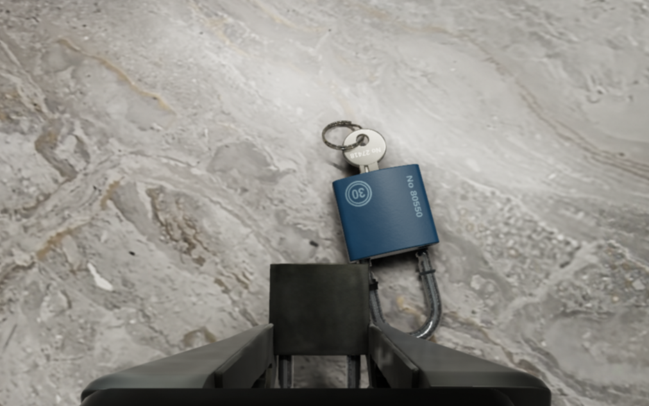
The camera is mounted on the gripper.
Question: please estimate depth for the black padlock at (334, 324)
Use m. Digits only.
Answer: 0.151

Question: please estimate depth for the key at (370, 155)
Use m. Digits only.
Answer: 0.207

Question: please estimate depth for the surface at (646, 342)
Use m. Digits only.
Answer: 0.200

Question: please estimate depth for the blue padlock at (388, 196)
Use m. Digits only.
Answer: 0.196

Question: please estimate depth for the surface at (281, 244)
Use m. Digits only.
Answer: 0.206

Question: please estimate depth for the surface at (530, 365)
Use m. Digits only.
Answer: 0.197

